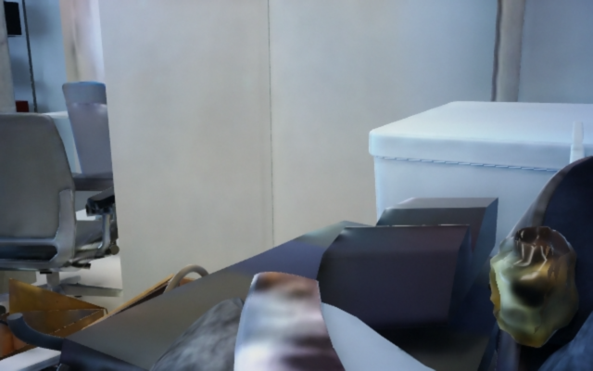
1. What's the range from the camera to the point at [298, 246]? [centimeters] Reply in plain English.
In this image, the depth of the point at [298, 246] is roughly 40.1 cm.
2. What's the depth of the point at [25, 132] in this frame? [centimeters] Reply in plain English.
The distance between the lens and the point at [25, 132] is 199.5 cm.
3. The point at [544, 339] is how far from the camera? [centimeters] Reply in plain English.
The camera sees the point at [544, 339] at a depth of 16.7 cm.
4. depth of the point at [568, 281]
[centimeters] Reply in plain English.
The point at [568, 281] lies at roughly 16.8 cm from the camera.
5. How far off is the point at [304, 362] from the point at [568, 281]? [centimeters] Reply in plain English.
The straight-line distance between the point at [568, 281] and the point at [304, 362] is 8.9 cm.
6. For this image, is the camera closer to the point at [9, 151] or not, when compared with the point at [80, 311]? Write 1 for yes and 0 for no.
0
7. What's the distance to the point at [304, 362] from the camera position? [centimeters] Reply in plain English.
Looking through the camera, the point at [304, 362] is about 12.8 cm away.
